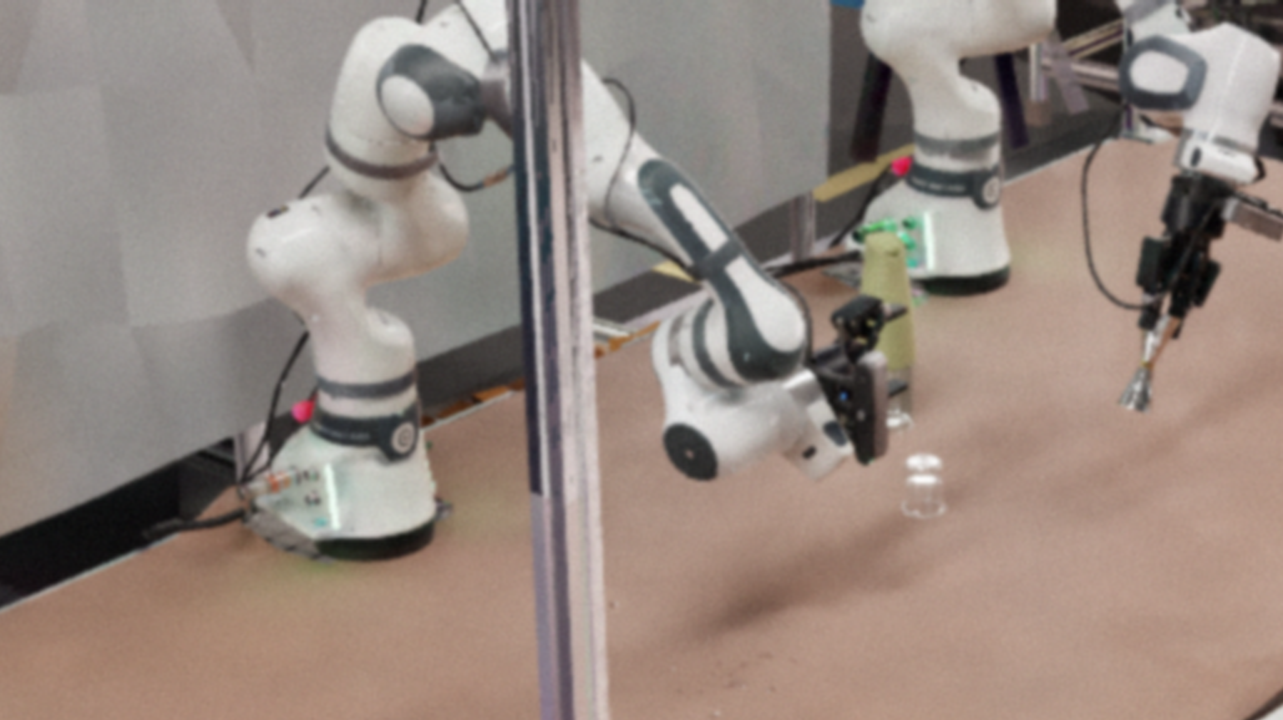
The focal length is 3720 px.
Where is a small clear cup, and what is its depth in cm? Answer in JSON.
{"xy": [932, 499], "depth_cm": 424.8}
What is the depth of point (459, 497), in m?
4.37
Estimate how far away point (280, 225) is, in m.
4.05
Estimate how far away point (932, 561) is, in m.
4.14
